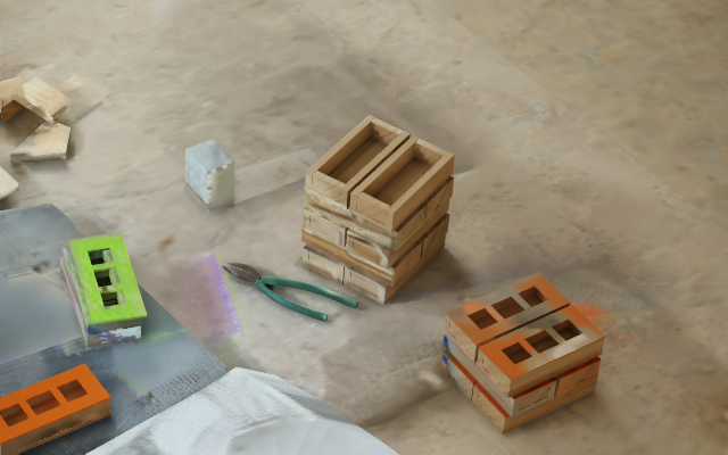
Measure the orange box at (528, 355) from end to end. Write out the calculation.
Physical size ≈ 18.8 cm
Endpoints: (486, 375), (594, 325)
Apparent size = √((594 - 486)² + (375 - 325)²) = 119 px
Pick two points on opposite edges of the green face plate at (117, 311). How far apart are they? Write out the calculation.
Physical size ≈ 8.4 cm
Endpoints: (82, 286), (132, 271)
Apparent size = √((132 - 82)² + (286 - 271)²) = 52 px
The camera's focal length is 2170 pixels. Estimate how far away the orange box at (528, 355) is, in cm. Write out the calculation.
Distance from the camera = focal length · physical size / apparent size = 2170 · 18.8 / 119 = 342.8 cm
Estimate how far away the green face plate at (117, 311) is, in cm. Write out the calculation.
Distance from the camera = focal length · physical size / apparent size = 2170 · 8.4 / 52 = 350.5 cm
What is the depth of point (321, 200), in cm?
347.5
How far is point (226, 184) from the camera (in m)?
3.651
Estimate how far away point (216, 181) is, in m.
3.631
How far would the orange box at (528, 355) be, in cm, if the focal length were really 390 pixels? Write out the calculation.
Distance from the camera = focal length · physical size / apparent size = 390 · 18.8 / 119 = 61.6 cm
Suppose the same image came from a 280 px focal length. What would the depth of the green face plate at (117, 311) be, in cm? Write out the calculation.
Distance from the camera = focal length · physical size / apparent size = 280 · 8.4 / 52 = 45.2 cm
